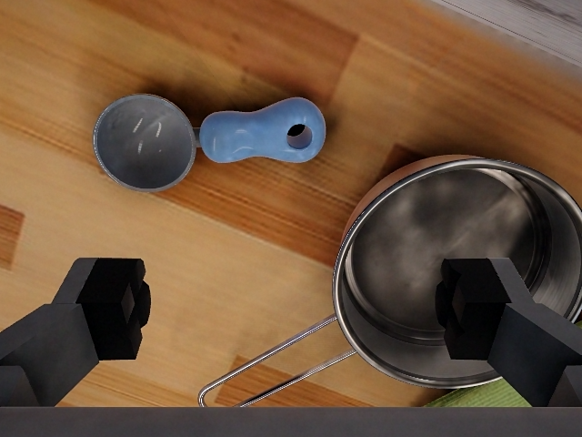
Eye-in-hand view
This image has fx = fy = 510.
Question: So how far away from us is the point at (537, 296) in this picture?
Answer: 217 millimetres.

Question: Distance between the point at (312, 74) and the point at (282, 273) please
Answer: 85 millimetres.

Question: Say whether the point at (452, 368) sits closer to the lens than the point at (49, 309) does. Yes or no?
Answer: No.

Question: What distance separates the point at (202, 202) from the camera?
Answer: 212 millimetres.

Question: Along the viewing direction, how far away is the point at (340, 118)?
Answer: 198 millimetres.

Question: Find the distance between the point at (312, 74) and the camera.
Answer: 192 millimetres.

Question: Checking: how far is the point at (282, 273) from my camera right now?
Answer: 224 millimetres.

